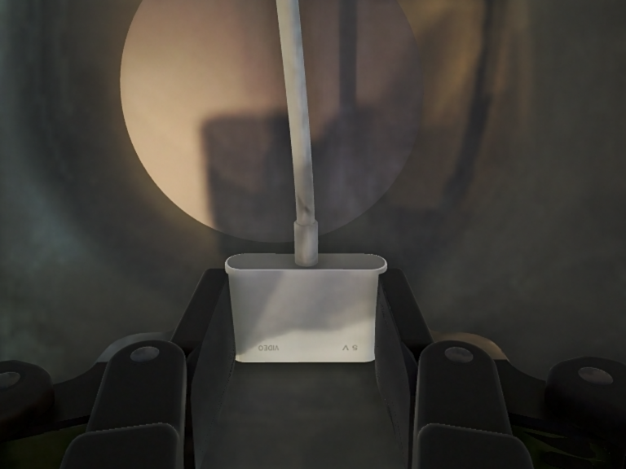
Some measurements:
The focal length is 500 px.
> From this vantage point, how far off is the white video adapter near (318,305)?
That's 11.8 cm.
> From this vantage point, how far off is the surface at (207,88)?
That's 13.3 cm.
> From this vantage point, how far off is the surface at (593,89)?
That's 11.1 cm.
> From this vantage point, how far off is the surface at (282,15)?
That's 9.1 cm.
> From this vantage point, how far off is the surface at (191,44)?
That's 12.9 cm.
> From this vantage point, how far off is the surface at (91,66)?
That's 12.9 cm.
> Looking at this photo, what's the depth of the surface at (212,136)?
The camera is 13.7 cm from the surface at (212,136).
